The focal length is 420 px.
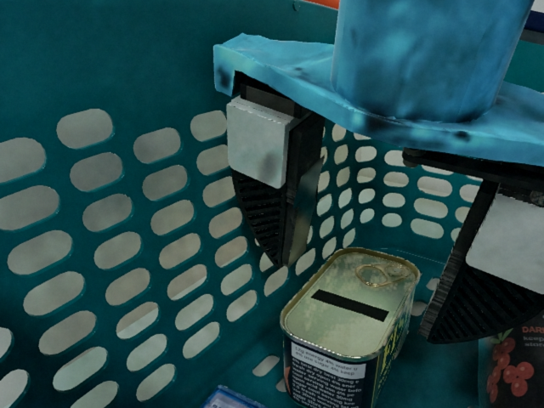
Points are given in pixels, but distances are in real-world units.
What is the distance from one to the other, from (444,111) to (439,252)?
0.832 ft

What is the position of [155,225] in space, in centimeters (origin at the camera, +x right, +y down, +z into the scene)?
(-8.2, 1.5, 29.6)

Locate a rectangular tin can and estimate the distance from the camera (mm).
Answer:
(366, 303), 234 mm

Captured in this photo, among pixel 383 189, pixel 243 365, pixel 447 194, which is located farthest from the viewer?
pixel 447 194

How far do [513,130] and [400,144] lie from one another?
0.034m

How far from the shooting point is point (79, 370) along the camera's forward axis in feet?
0.853

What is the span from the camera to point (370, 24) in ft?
0.398

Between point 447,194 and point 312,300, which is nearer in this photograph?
point 312,300

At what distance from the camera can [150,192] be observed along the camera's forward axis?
0.285 meters

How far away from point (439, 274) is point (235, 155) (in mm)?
226

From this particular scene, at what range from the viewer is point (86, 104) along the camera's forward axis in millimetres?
166

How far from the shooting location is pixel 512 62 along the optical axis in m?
0.292

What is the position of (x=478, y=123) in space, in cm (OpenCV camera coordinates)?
(6.5, -2.5, 13.2)

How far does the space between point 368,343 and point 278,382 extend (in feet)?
0.233

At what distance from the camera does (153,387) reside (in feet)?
0.811

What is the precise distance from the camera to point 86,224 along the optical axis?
252mm

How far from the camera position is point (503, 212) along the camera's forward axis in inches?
5.64

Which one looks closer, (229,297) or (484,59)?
(484,59)
